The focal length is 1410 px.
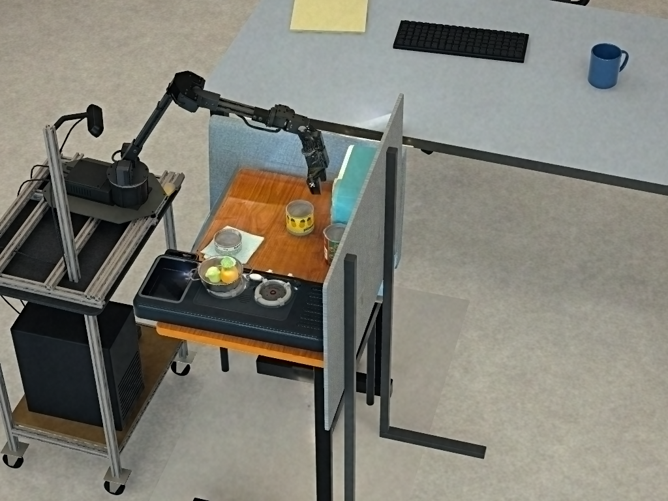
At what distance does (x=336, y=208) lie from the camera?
3.223 meters

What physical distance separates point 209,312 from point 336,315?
33.1 centimetres

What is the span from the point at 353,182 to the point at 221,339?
0.482m

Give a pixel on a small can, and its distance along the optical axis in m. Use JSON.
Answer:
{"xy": [233, 243], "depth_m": 3.270}

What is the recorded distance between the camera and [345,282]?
114.36 inches

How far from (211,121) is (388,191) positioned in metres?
0.584

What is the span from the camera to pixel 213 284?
3087 mm

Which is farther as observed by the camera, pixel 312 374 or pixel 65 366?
pixel 312 374

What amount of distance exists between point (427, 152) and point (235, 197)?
136.0cm

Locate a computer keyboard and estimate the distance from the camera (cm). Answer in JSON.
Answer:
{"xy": [436, 37], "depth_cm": 387.0}

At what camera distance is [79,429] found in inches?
140.36

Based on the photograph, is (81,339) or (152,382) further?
(152,382)

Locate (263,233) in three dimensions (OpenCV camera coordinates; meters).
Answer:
(-0.166, -0.041, 3.338)

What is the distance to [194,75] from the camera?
3165 millimetres

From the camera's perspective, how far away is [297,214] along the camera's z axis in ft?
10.866

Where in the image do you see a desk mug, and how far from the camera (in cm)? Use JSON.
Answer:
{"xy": [600, 64], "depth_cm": 366.4}

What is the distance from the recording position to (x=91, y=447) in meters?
3.542

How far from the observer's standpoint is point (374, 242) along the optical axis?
10.437ft

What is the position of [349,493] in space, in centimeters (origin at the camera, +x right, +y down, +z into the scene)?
(3.8, 58.0, 335.8)

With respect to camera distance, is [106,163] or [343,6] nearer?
[106,163]

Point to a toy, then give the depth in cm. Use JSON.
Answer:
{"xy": [226, 276], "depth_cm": 311.5}
